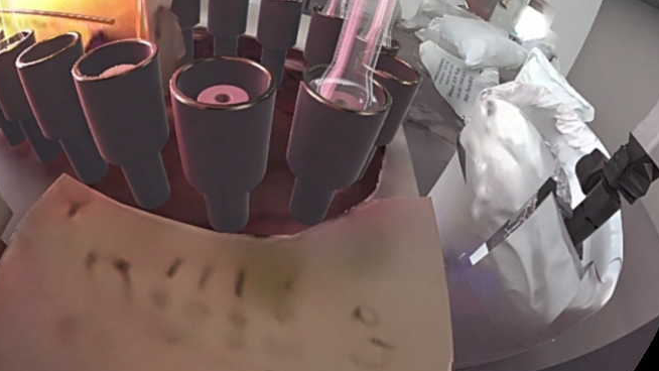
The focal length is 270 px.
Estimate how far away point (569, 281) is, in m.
0.23
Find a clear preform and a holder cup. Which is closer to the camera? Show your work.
Clear preform: pixel (367, 9), depth ≈ 8.1 cm
Holder cup: pixel (339, 136), depth ≈ 10.2 cm
Compare the depths: 8.1 < 10.2
Closer: clear preform
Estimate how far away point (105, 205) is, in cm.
9.2
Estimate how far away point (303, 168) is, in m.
0.12
